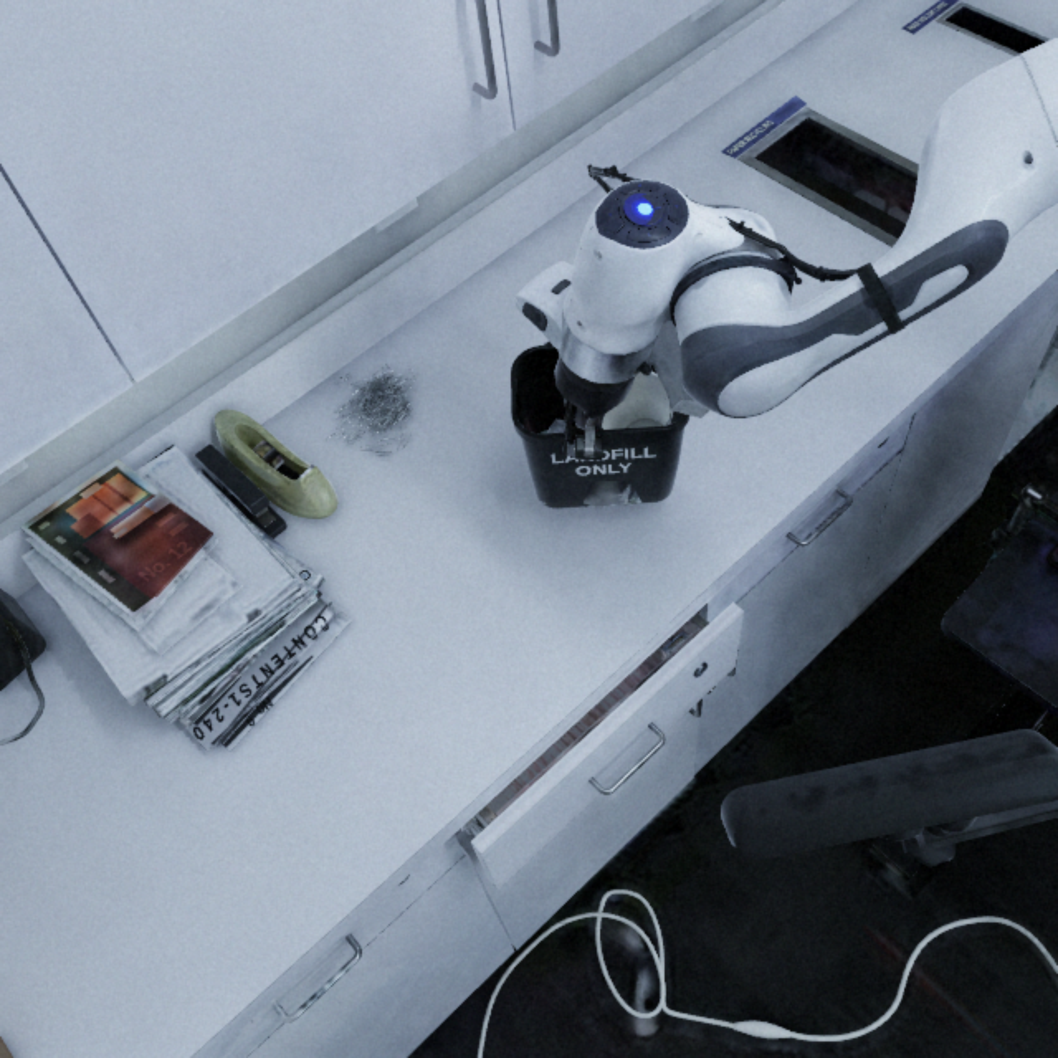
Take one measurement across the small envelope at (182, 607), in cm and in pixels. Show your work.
Physical span ≈ 11.5 cm
Edges: (144, 641), (225, 570)
Span in pixels = √((225 − 144)² + (641 − 570)²) = 108 px
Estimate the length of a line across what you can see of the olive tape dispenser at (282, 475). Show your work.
Physical span ≈ 19.2 cm
Edges: (215, 424), (333, 514)
Span in pixels = √((333 − 215)² + (514 − 424)²) = 148 px
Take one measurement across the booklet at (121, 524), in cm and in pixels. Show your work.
Physical span ≈ 13.6 cm
Edges: (80, 576), (153, 486)
Span in pixels = √((153 − 80)² + (576 − 486)²) = 116 px
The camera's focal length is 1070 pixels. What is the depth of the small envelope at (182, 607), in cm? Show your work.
Distance from the camera = focal length × physical span ÷ span in pixels = 1070 × 11.5 ÷ 108 = 113.9 cm
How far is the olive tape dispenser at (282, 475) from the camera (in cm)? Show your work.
Distance from the camera = focal length × physical span ÷ span in pixels = 1070 × 19.2 ÷ 148 = 138.8 cm
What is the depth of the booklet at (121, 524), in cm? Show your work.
Distance from the camera = focal length × physical span ÷ span in pixels = 1070 × 13.6 ÷ 116 = 125.4 cm
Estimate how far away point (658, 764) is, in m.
1.67
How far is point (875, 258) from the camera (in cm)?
150.8
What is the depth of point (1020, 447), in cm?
232.5
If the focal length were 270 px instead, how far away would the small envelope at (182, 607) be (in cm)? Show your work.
Distance from the camera = focal length × physical span ÷ span in pixels = 270 × 11.5 ÷ 108 = 28.8 cm
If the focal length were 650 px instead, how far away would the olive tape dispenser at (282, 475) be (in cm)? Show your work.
Distance from the camera = focal length × physical span ÷ span in pixels = 650 × 19.2 ÷ 148 = 84.3 cm
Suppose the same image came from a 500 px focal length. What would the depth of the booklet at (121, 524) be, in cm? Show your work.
Distance from the camera = focal length × physical span ÷ span in pixels = 500 × 13.6 ÷ 116 = 58.6 cm
